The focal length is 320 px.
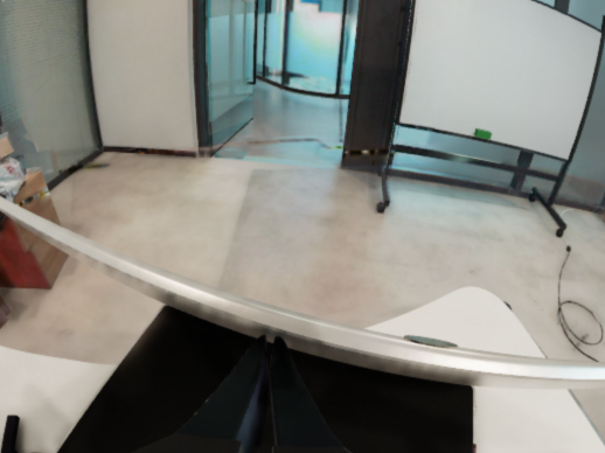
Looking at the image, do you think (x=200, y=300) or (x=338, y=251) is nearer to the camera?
(x=200, y=300)

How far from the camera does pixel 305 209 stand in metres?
1.780

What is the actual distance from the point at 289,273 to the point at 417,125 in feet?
3.657

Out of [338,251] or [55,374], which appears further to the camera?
[338,251]

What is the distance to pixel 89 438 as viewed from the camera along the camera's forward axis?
183 mm

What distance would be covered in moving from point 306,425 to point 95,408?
259mm

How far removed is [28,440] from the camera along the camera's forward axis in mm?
170

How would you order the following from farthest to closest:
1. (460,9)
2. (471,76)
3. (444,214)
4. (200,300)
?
1. (444,214)
2. (471,76)
3. (460,9)
4. (200,300)

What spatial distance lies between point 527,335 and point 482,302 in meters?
0.074

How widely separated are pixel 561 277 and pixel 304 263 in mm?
1436

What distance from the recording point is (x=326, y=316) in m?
1.180

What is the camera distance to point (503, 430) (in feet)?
0.712

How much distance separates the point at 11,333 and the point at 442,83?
2438 mm

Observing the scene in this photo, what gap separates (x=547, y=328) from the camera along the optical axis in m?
1.090

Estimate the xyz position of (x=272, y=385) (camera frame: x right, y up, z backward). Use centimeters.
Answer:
(-0.8, -4.1, -7.6)

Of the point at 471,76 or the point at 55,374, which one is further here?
the point at 471,76

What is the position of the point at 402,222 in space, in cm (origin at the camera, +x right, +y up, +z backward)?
(55.7, 2.1, -172.6)

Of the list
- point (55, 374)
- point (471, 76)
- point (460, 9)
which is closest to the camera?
point (55, 374)

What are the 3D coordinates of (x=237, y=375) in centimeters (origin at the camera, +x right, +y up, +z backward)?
(-1.7, -4.0, -7.8)

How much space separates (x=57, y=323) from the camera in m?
0.997

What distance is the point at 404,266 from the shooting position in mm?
1427

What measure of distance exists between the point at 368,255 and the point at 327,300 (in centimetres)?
35.7

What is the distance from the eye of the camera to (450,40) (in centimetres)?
137.9
